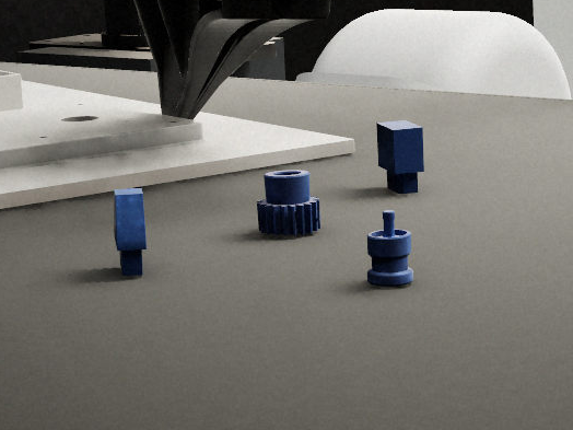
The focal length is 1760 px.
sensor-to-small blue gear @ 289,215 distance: 61.1 cm.
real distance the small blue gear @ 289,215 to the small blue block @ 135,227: 7.0 cm.
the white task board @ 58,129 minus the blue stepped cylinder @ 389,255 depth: 25.1 cm.
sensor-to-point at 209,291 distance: 54.0 cm.
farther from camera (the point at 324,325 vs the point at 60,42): The point at 60,42.
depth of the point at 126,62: 122.8 cm.
